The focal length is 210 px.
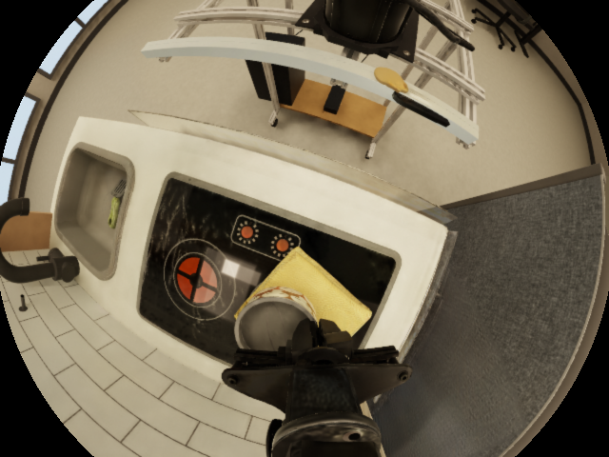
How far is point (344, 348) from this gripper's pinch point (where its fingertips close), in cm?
5.4

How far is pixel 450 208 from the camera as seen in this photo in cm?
47.5

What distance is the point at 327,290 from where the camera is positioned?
19.2cm

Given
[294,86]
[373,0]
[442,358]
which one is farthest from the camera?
[294,86]

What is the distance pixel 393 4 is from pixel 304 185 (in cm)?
20.1

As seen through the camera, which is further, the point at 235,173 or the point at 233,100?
the point at 233,100

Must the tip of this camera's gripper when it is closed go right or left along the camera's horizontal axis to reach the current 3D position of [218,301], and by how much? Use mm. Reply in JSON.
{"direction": "left", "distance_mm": 99}

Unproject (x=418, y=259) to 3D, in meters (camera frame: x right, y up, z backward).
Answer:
(0.124, -0.034, -0.209)

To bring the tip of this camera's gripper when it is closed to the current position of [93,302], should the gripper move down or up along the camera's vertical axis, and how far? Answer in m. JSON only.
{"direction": "down", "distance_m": 0.034}

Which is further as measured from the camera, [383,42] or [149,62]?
[149,62]

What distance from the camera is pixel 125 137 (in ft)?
0.69

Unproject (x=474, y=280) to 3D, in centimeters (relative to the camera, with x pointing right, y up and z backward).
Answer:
(32.0, -9.8, -30.6)

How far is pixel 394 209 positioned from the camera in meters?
0.21

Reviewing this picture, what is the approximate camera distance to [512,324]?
17.9 centimetres

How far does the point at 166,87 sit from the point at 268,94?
760 millimetres

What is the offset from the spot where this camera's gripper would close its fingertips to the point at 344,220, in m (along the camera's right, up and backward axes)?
(0.032, 0.089, -0.057)

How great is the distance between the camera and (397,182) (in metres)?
0.89

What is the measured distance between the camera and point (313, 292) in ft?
0.63

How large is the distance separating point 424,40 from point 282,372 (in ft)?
2.57

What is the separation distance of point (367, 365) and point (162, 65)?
1.71 metres

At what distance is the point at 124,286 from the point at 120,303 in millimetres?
31

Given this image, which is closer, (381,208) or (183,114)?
(381,208)

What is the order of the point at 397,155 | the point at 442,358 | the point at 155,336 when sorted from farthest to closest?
the point at 397,155
the point at 442,358
the point at 155,336

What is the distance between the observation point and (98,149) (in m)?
0.20

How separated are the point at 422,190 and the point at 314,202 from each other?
34.91 inches

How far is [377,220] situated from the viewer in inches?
8.25

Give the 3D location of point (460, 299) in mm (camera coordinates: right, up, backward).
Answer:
(306, -140, -328)
